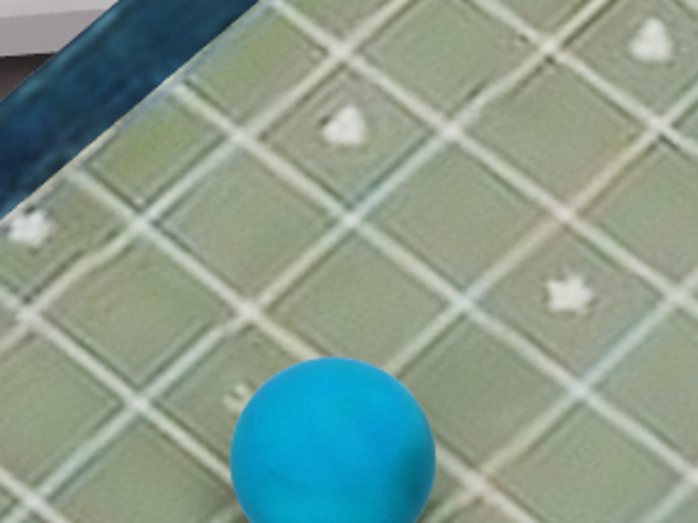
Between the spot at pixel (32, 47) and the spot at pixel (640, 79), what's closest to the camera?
When the spot at pixel (32, 47) and the spot at pixel (640, 79) are compared by distance to the camera, the closer is the spot at pixel (640, 79).
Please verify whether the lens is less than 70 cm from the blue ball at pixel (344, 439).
No
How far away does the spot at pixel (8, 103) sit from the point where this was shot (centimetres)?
The camera is separated from the spot at pixel (8, 103) by 143 cm.
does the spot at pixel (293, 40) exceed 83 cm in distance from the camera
Yes
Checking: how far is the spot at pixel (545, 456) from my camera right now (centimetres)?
The camera sees the spot at pixel (545, 456) at a depth of 134 cm.
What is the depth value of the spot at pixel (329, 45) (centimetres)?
Relative to the camera, the spot at pixel (329, 45) sits at a depth of 144 cm.
